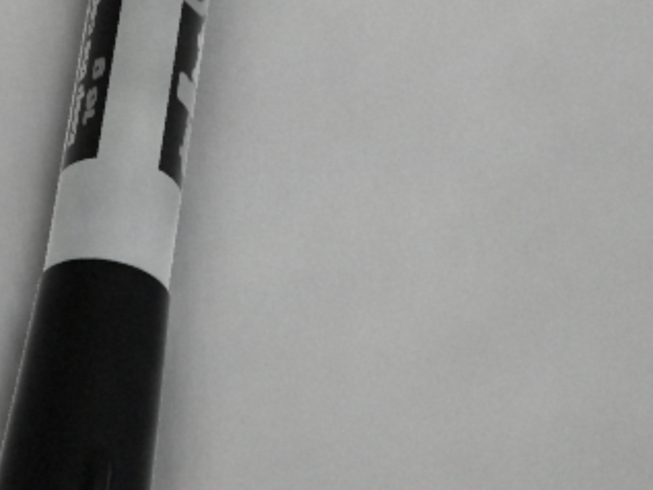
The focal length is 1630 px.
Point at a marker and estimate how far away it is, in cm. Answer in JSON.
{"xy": [149, 66], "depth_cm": 20.5}
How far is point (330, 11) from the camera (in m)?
0.23
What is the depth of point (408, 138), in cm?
22.0
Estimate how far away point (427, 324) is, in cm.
21.0
